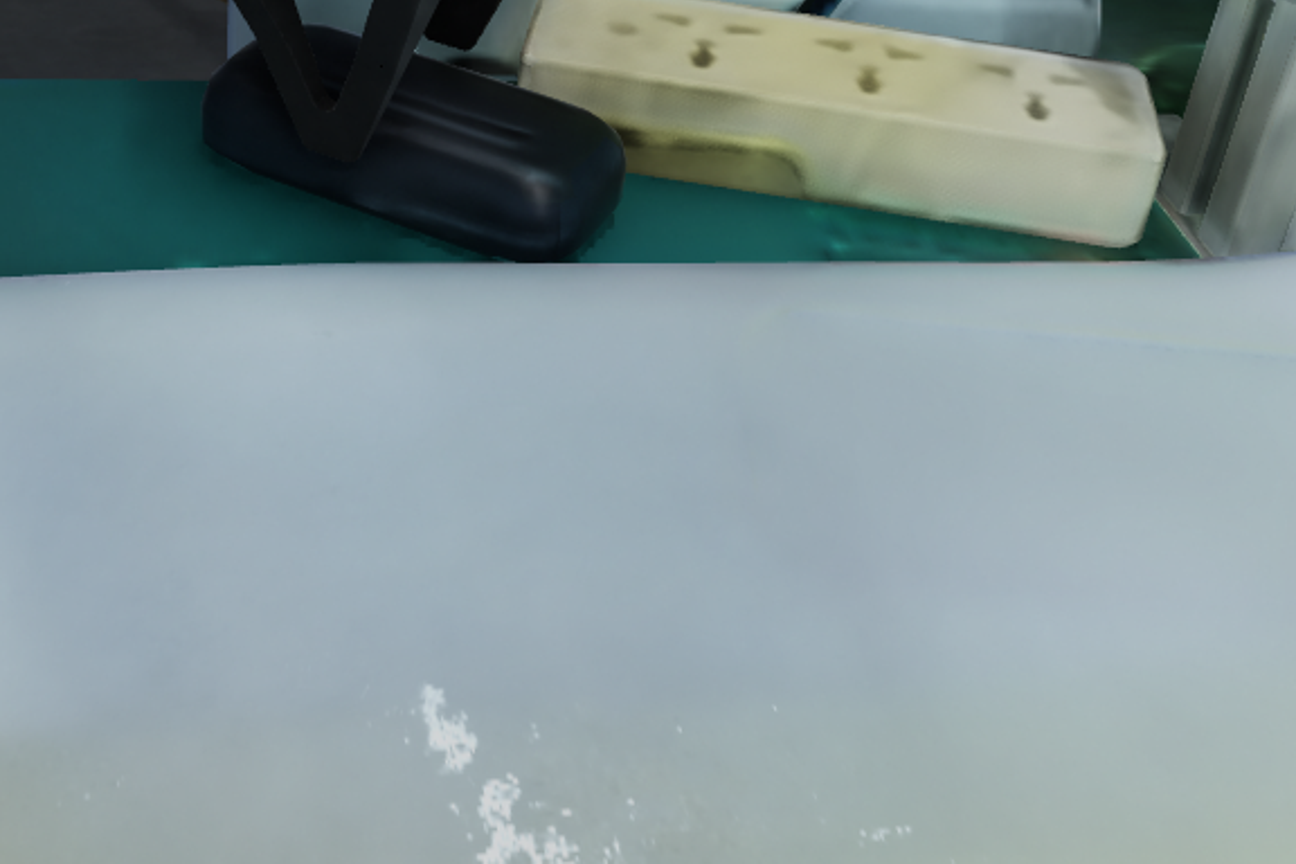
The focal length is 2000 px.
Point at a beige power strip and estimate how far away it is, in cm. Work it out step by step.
Location: (831, 122)
Endpoints: (519, 62), (1165, 162)
Size in the image = sqrt((1165 - 519)^2 + (162 - 62)^2) = 654 px
Actual size ≈ 16.9 cm
Depth = focal length * actual size / size in the image = 2000 * 16.9 / 654 = 51.7 cm
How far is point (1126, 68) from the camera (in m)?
0.56
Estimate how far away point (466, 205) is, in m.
0.48
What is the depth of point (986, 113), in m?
0.52
